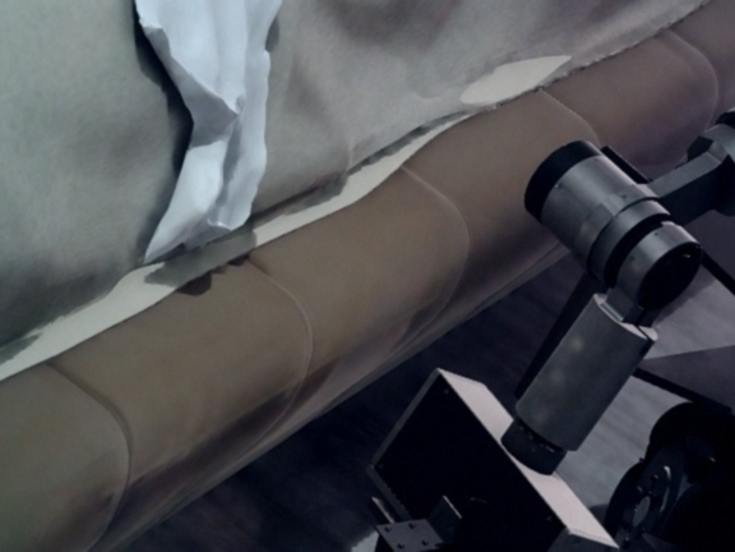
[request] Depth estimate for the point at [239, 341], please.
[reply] 7.1 feet
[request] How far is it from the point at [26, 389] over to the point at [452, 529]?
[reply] 0.8 feet
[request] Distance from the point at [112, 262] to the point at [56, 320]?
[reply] 0.2 feet
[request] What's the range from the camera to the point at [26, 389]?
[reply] 6.6 feet
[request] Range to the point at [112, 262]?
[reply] 6.9 feet
